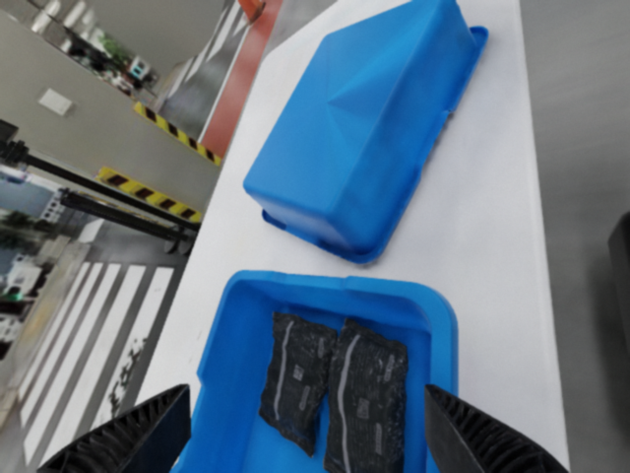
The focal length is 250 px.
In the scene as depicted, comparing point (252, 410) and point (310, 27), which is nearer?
point (252, 410)

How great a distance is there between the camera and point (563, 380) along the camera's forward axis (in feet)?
2.15

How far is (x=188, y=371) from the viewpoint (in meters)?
0.40

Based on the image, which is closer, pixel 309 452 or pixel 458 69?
pixel 309 452

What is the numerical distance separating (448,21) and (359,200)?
0.21 meters

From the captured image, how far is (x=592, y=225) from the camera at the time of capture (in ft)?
2.40

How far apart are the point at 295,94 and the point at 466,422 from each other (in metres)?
0.40

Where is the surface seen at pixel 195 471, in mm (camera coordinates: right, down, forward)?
(-117, 230, 245)

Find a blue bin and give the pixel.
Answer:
(368,85)

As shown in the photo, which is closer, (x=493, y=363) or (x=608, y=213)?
(x=493, y=363)

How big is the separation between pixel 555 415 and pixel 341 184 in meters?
0.22

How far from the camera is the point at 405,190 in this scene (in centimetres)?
28.0

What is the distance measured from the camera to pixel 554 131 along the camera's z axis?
2.891 ft

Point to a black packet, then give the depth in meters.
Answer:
(367, 424), 0.196 meters

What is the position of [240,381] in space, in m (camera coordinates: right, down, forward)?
(-0.084, 0.164, 0.282)

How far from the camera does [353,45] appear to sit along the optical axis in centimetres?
31.9

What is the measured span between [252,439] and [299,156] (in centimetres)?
32.9

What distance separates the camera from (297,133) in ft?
1.05

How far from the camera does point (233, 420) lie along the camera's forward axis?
272 mm
